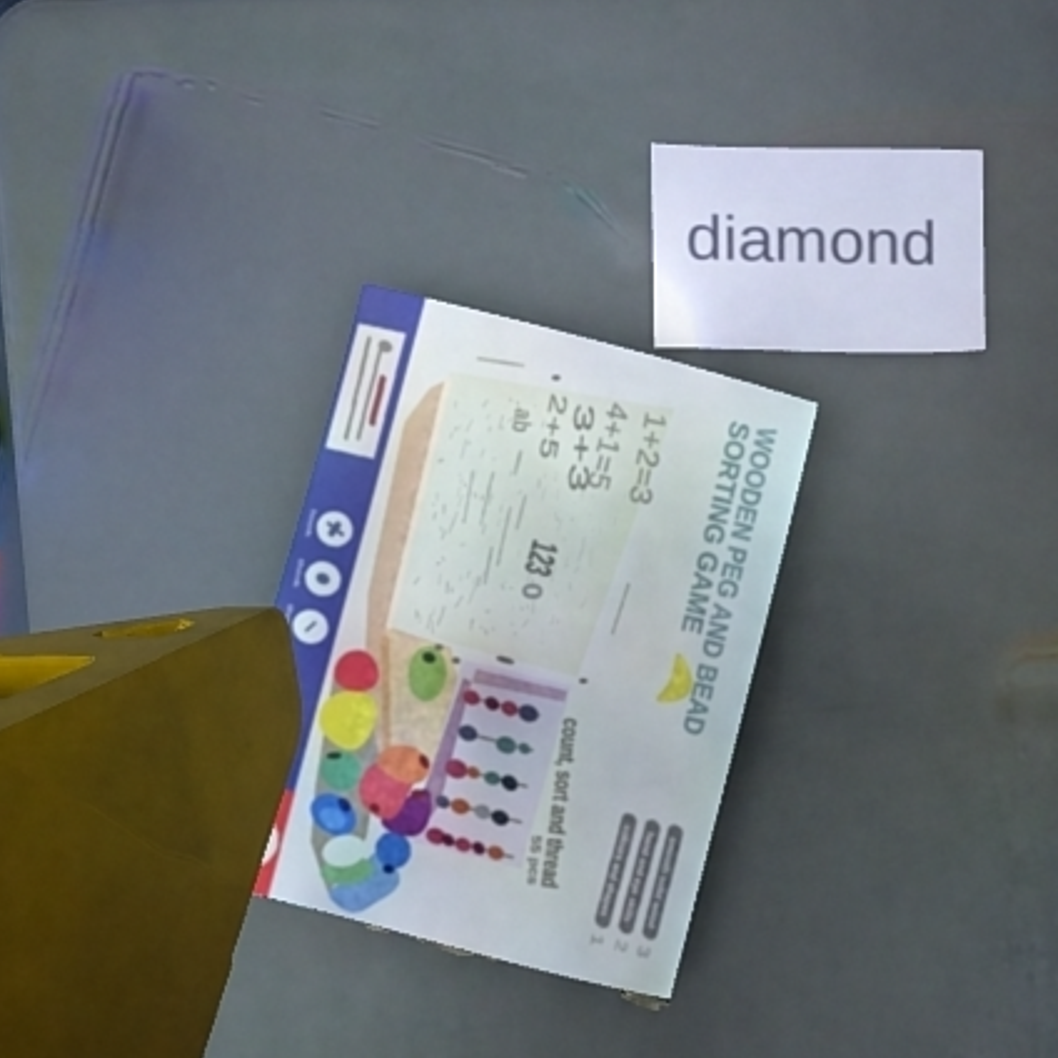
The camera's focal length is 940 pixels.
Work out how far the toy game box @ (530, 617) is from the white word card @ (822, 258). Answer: 171 mm
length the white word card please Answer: 123 mm
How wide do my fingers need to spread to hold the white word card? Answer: 76 mm
